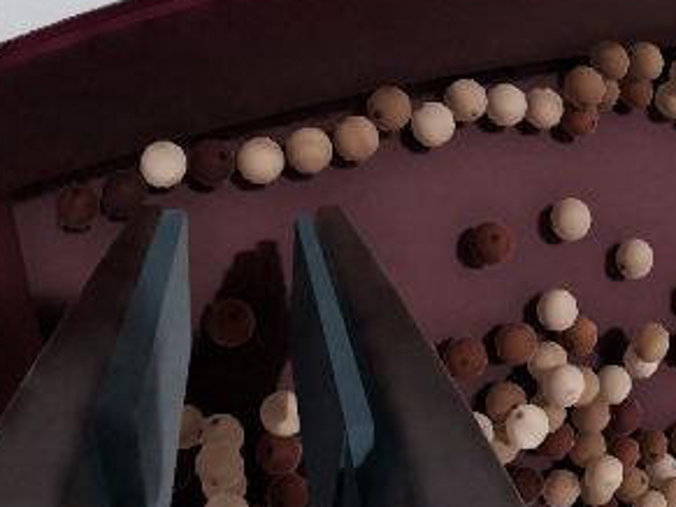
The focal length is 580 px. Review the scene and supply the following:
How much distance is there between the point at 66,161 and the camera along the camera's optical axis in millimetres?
86

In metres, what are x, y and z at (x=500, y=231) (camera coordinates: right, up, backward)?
(0.029, 0.004, -0.098)

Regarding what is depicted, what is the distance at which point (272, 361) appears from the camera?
0.10m

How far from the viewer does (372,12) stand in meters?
0.06

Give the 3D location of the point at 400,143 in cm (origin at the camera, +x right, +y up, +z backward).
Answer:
(1.2, 2.0, -10.3)

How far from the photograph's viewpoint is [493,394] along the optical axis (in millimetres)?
101

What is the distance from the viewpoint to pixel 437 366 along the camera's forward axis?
44mm

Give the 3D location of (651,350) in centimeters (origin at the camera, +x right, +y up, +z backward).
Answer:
(6.1, -1.7, -9.8)

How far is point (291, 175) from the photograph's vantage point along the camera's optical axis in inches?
3.94

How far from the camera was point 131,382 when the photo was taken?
39 mm

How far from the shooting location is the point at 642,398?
0.370ft

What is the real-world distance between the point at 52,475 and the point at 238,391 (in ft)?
0.23

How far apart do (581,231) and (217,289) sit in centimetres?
6.8

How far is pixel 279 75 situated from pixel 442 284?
0.159 feet

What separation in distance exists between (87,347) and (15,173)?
2.20 inches

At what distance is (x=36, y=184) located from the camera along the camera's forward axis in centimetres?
9.2

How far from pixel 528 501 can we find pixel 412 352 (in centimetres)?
7.4
